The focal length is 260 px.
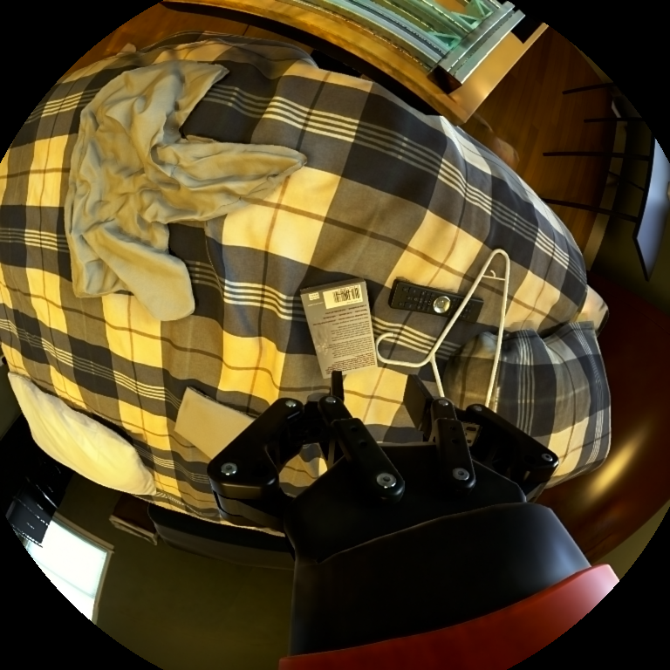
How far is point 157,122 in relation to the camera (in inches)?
8.66

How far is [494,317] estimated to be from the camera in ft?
1.565

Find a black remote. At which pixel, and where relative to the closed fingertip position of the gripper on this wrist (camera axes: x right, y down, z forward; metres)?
(412, 291), offset (0.103, -0.104, 0.248)

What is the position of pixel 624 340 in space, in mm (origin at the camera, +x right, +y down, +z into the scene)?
(1091, 21, 535)

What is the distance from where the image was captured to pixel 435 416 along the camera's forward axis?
0.110 m

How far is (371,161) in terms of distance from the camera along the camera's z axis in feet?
1.067

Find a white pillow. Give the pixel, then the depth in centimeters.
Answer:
[90,449], 48.0 centimeters

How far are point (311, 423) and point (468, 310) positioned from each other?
43.0 cm

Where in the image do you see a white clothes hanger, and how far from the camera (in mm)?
[432,356], 446 mm

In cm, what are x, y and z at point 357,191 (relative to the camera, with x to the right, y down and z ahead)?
(3.4, -21.8, 35.2)

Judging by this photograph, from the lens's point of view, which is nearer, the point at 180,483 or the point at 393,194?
the point at 393,194

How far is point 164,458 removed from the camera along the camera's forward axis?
0.617 meters

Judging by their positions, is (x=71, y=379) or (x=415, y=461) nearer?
(x=415, y=461)

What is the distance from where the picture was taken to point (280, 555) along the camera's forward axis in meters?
1.326

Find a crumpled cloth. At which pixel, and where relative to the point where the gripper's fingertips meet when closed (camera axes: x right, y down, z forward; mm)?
(146,154), offset (-300, -294, 72)

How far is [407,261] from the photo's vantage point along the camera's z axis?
0.414 meters

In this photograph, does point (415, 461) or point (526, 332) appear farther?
point (526, 332)

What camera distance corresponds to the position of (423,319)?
47.4cm

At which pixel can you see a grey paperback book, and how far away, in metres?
[342, 324], 0.431 metres

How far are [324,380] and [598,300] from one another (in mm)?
872

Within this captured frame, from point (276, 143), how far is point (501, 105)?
123.0 cm

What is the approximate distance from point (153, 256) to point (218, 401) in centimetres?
33.6
